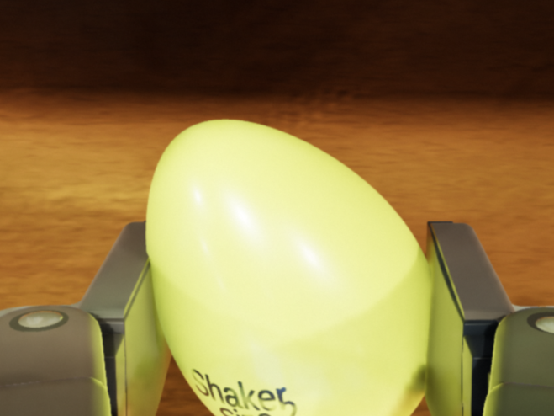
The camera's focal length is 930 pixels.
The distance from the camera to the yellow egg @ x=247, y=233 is 0.111 metres.
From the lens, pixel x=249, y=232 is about 0.111 metres away.
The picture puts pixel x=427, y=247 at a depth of 0.137 metres.
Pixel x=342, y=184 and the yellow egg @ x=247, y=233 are 0.015 metres apart.
